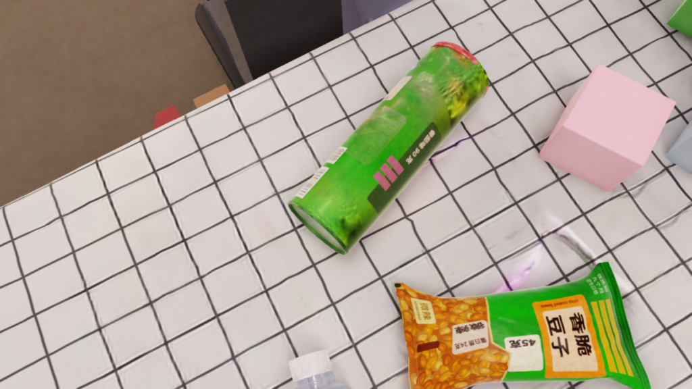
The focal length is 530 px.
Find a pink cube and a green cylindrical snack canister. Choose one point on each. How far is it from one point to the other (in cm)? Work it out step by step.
Pink cube: at (610, 106), depth ≈ 44.2 cm
Green cylindrical snack canister: at (405, 138), depth ≈ 44.3 cm
Gap across the image ≈ 17.2 cm
Depth gap = 44.3 - 44.2 = 0.1 cm
Total distance = sqrt(gap across the image^2 + depth gap^2) = sqrt(17.2^2 + 0.1^2) = 17.2 cm
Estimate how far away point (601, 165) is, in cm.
45.5
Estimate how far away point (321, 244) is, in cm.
48.2
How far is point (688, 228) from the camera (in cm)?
47.0
